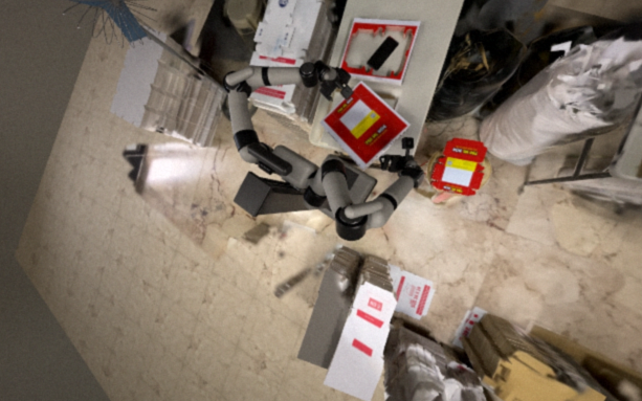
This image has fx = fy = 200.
Prompt: the spot at pixel (302, 70) or the blue fan located at (128, 23) nearer to camera
Use a full sentence.
Response: Of the spot at pixel (302, 70) and the blue fan located at (128, 23), the shallower in depth is the spot at pixel (302, 70).

Prompt: How far away from the viewer does the spot at pixel (504, 110) sit? No need to be exact. Tell me briefly.
Response: The spot at pixel (504, 110) sits 4 feet from the camera.

Prompt: i need the depth for the spot at pixel (450, 67)
No need to be exact. Use a full sentence.
Response: In this image, the depth of the spot at pixel (450, 67) is roughly 4 feet.

Prompt: what's the real distance the spot at pixel (302, 70) to the blue fan located at (128, 23)
No need to be exact. Use a full sentence.
Response: The estimated distance from the blue fan located at (128, 23) to the spot at pixel (302, 70) is 4 feet.

Prompt: Depth comparison between the spot at pixel (562, 125) and the spot at pixel (459, 102): which is farther? Use a full sentence.
Response: Measured from the camera, the farther of the spot at pixel (562, 125) and the spot at pixel (459, 102) is the spot at pixel (459, 102).

Prompt: please estimate depth for the spot at pixel (402, 348)
No need to be exact. Use a full sentence.
Response: From where the picture was taken, the spot at pixel (402, 348) is about 4 feet away.

